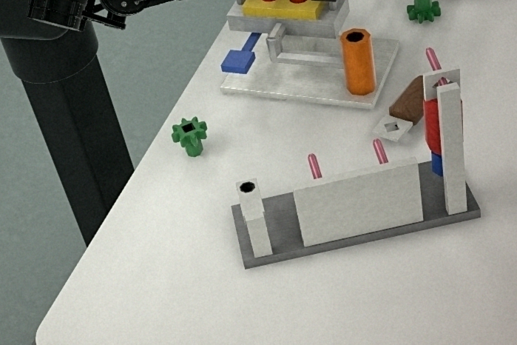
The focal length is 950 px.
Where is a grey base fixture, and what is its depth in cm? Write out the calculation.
Pixel: (308, 72)
Endpoints: (250, 34), (397, 51)
Size in the image = √((397 − 250)² + (51 − 34)²) = 148 px
Actual size ≈ 19.9 cm
Depth = focal length × actual size / size in the image = 950 × 19.9 / 148 = 127.7 cm
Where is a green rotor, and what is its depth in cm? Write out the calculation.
Pixel: (190, 140)
Endpoints: (171, 134), (206, 137)
Size in the image = √((206 − 171)² + (137 − 134)²) = 35 px
Actual size ≈ 4.4 cm
Depth = focal length × actual size / size in the image = 950 × 4.4 / 35 = 119.4 cm
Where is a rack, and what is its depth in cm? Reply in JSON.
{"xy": [267, 233], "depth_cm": 103.8}
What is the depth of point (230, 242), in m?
1.104
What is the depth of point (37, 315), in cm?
207.4
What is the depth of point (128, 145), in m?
2.460
